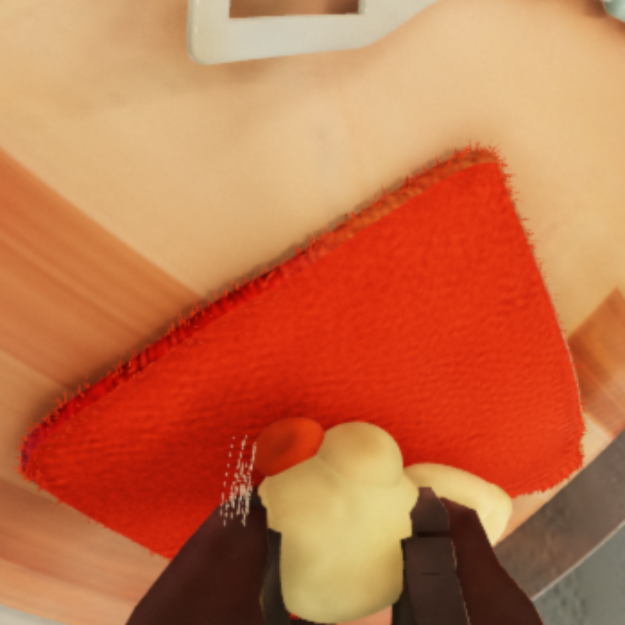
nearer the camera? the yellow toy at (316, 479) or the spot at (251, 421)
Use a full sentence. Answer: When the yellow toy at (316, 479) and the spot at (251, 421) are compared by distance to the camera, the closer is the yellow toy at (316, 479).
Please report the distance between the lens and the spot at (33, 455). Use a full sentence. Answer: The camera is separated from the spot at (33, 455) by 10.1 cm.
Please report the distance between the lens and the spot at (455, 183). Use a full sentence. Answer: The spot at (455, 183) is at a depth of 9.6 cm.
